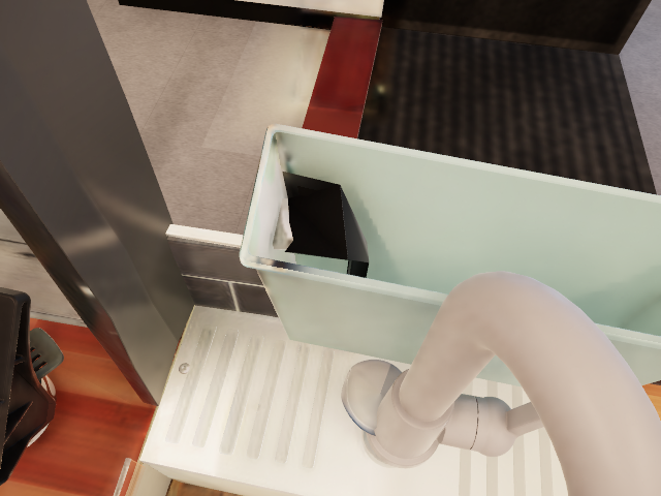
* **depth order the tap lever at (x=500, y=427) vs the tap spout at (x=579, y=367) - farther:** the tap lever
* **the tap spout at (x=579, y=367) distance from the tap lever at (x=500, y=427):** 17 centimetres
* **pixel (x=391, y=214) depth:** 25 centimetres
